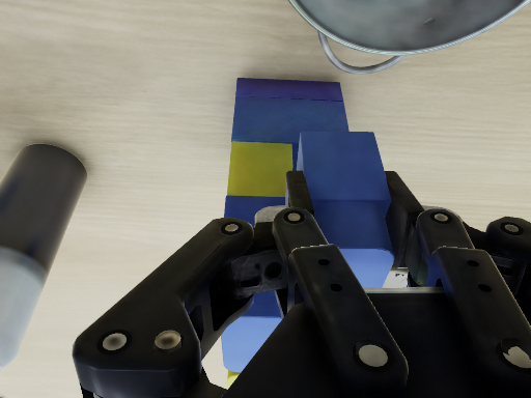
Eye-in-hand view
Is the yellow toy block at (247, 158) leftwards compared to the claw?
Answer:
Yep
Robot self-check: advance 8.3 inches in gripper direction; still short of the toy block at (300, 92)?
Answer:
Nope
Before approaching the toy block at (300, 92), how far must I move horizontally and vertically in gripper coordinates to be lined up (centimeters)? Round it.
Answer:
The gripper should go 1 centimeter to the left and 2 centimeters up.
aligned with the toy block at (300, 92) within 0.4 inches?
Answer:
Nope
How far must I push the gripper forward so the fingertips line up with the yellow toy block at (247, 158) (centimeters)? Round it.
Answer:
Still 4 centimeters.
